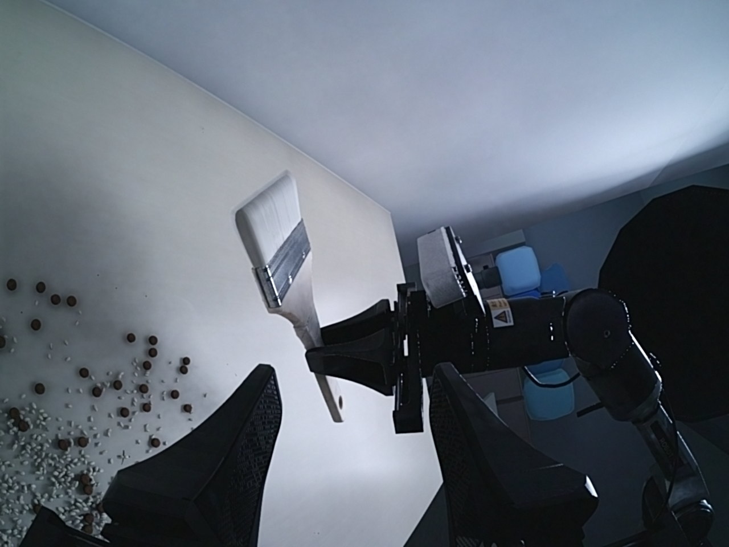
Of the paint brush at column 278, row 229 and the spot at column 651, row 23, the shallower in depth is the paint brush at column 278, row 229.
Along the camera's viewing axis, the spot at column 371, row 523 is 45.7 centimeters out.
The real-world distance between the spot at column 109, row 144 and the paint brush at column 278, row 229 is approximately 18.2 centimeters.
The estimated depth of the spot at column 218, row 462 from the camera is 7.1 centimeters.
